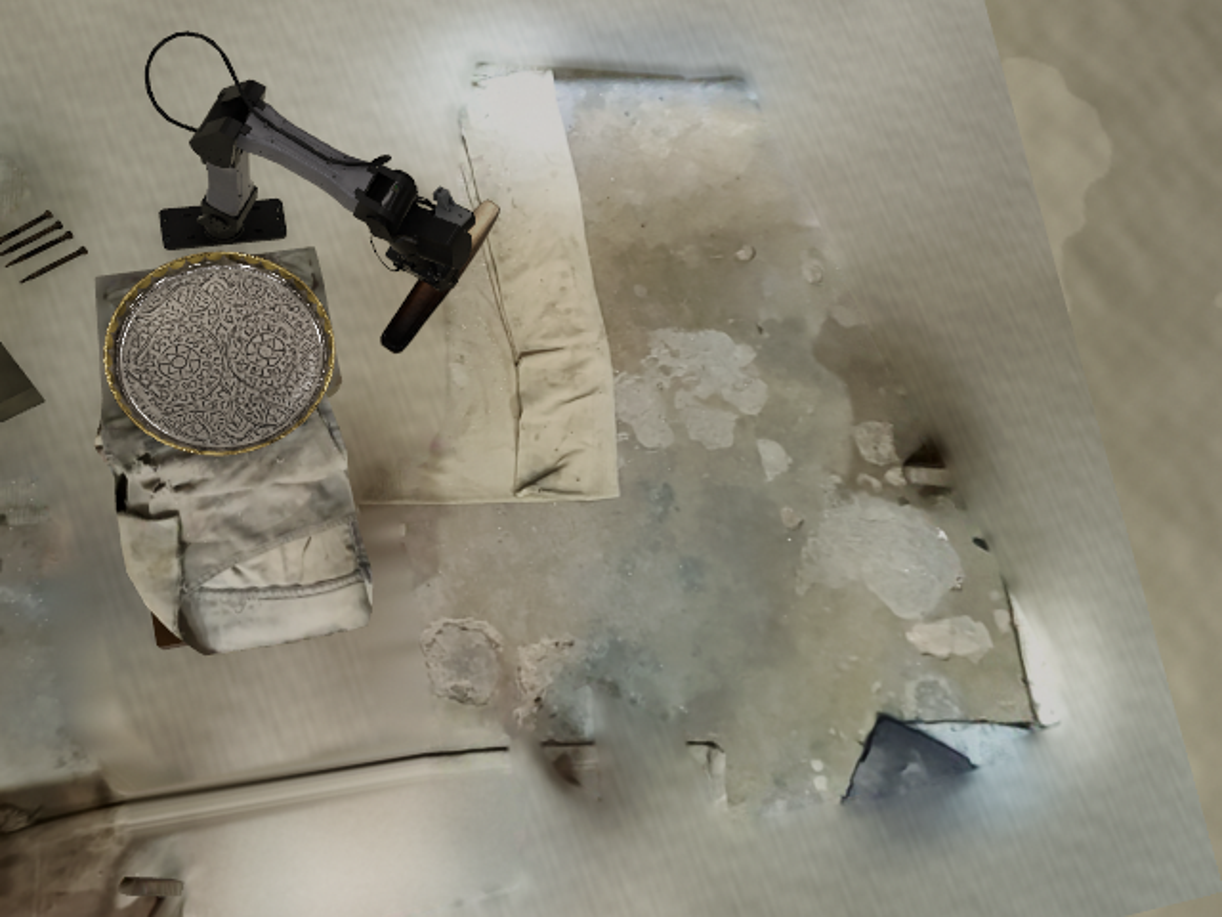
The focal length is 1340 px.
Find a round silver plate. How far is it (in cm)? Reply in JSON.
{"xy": [262, 339], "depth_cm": 191.5}
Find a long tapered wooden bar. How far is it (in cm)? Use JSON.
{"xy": [396, 333], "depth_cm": 206.6}
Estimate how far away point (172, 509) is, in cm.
183.8
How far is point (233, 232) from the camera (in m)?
2.21
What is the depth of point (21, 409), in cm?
210.0
